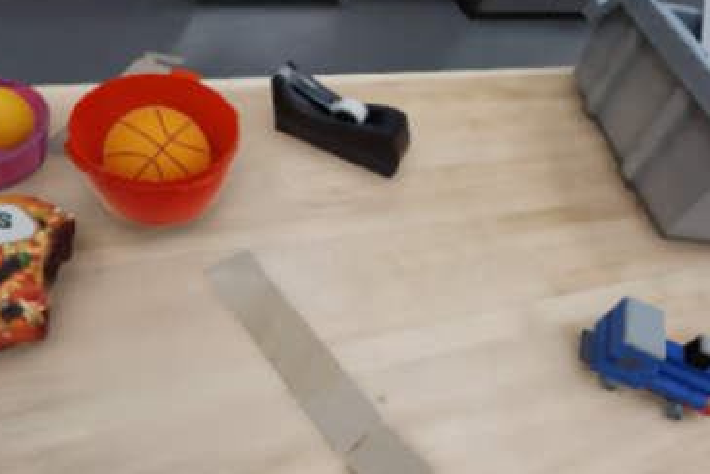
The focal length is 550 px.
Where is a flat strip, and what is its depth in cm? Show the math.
Location: (337, 413)
Opposite edges: (295, 396), (336, 362)
Apparent size = sqrt((336 - 295)^2 + (396 - 362)^2) = 53 px
Real size: about 4.2 cm
Distance = focal length * real size / apparent size = 550 * 4.2 / 53 = 43.6 cm
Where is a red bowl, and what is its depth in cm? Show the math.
Location: (149, 204)
Opposite edges: (98, 85), (214, 201)
Apparent size = sqrt((214 - 98)^2 + (201 - 85)^2) = 164 px
Real size: about 14.4 cm
Distance = focal length * real size / apparent size = 550 * 14.4 / 164 = 48.3 cm
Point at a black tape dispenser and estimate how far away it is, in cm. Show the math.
Location: (382, 146)
Opposite edges: (271, 90), (407, 152)
Apparent size = sqrt((407 - 271)^2 + (152 - 90)^2) = 149 px
Real size: about 15.7 cm
Distance = focal length * real size / apparent size = 550 * 15.7 / 149 = 58.0 cm
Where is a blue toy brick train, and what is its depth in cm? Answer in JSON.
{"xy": [641, 349], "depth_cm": 42.8}
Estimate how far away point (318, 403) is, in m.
0.412
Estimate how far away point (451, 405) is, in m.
0.434
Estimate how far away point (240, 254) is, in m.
0.487
